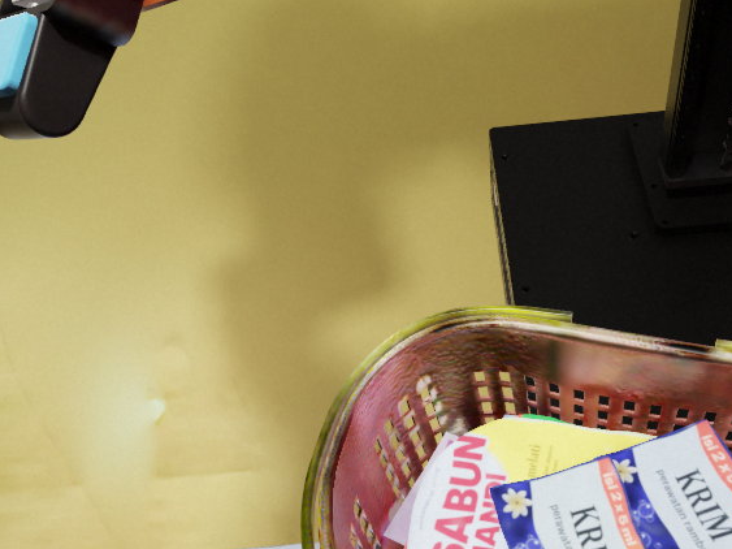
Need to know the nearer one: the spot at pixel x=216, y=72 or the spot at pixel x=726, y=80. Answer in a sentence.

It looks like the spot at pixel x=726, y=80 is nearer.

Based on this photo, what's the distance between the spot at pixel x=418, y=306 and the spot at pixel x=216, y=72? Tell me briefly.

Around 0.79 m, point to point.

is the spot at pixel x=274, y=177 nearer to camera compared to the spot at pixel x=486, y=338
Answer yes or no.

no

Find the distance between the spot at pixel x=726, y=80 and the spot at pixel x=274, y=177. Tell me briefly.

About 0.96 m, straight-line.

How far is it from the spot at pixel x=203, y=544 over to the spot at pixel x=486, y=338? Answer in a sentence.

I get 0.96 m.

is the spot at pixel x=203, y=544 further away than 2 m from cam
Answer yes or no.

no

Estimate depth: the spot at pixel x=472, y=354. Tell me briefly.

Maybe 0.52 m.

